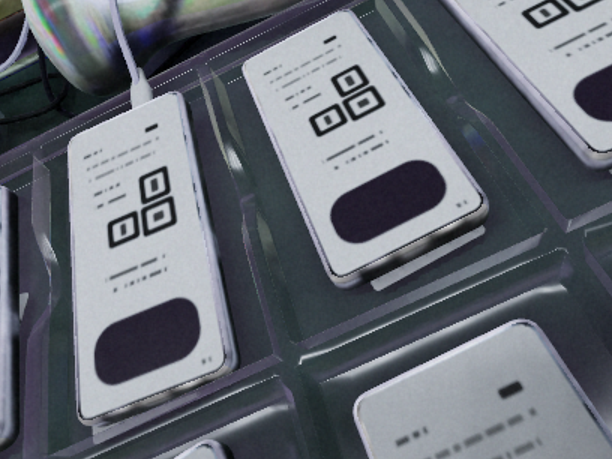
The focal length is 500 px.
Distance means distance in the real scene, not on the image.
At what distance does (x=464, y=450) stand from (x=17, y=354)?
186 mm

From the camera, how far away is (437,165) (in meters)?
0.183

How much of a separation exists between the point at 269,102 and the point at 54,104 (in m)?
0.152

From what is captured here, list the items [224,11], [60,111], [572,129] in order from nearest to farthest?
[572,129], [224,11], [60,111]

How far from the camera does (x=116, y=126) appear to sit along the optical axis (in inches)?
9.59

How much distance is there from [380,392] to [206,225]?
96 mm

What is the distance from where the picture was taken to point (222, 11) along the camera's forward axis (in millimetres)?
257

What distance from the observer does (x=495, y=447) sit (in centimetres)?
13.2

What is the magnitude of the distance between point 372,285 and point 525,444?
71 millimetres

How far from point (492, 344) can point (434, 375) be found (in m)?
0.020

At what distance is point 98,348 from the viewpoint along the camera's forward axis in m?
0.193

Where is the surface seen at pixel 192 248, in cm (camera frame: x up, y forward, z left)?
(-0.7, 19.9, 4.4)

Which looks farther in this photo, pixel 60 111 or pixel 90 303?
pixel 60 111

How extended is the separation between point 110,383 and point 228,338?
0.154ft

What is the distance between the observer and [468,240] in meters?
0.174

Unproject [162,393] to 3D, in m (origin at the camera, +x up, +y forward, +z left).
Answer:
(-0.057, 0.176, 0.049)

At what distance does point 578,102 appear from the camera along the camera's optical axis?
6.90 inches

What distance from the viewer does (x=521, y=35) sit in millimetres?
200

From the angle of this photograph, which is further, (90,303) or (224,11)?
(224,11)

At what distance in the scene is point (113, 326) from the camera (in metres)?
0.195

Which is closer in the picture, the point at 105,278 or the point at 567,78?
the point at 567,78

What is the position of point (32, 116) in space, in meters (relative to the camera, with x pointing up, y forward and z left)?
(0.066, 0.306, 0.160)

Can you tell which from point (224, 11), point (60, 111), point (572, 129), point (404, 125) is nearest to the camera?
point (572, 129)
